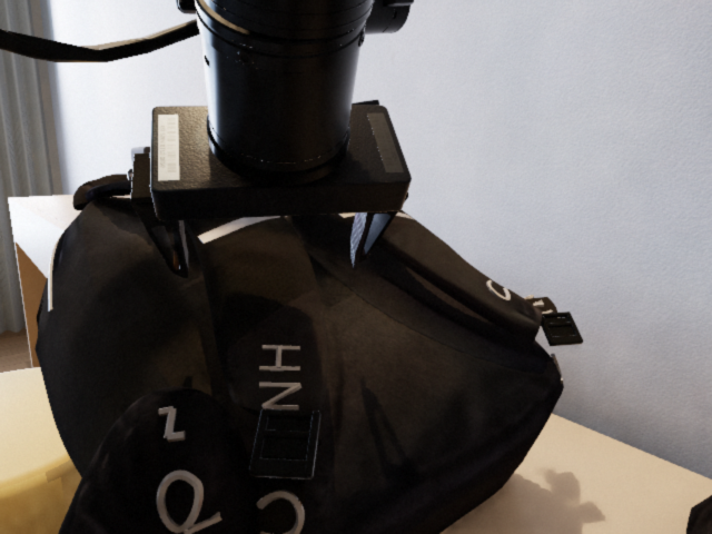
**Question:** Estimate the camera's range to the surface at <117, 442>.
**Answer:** That's 22.4 centimetres.

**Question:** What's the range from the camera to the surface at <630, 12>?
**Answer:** Maybe 48.2 centimetres.

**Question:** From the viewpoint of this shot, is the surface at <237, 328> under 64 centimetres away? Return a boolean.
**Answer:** True

